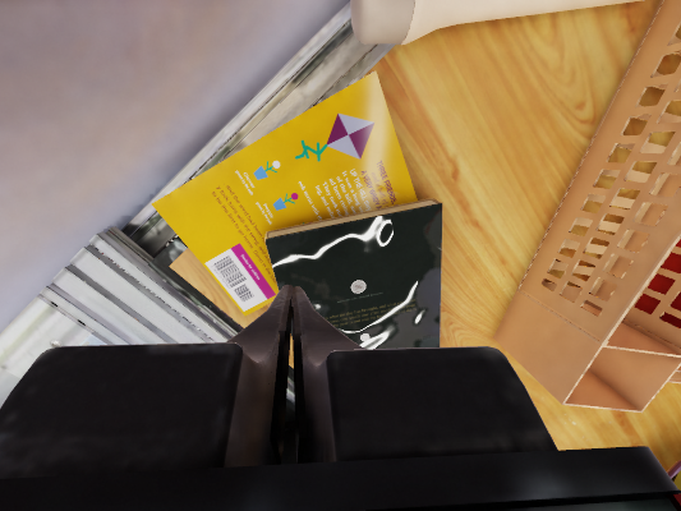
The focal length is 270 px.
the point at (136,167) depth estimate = 18.2 cm
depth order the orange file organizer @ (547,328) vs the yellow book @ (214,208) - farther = the orange file organizer
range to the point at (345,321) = 26.6 cm
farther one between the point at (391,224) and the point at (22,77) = the point at (391,224)
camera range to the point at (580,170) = 27.1 cm
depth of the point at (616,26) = 23.7 cm
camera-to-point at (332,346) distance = 6.9 cm
